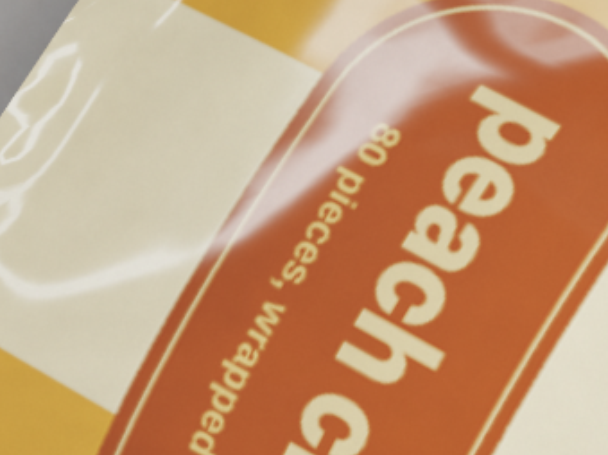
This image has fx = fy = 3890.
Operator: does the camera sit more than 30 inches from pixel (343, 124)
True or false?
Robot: False
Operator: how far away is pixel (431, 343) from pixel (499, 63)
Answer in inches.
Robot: 1.5 inches
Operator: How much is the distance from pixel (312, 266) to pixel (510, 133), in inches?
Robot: 1.2 inches
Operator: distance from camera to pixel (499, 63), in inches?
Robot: 19.8 inches
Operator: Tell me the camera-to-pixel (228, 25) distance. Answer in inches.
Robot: 20.5 inches
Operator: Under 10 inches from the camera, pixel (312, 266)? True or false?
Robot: False
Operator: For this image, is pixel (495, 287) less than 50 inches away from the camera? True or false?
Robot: True
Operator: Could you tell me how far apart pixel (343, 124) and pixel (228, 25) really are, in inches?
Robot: 1.0 inches
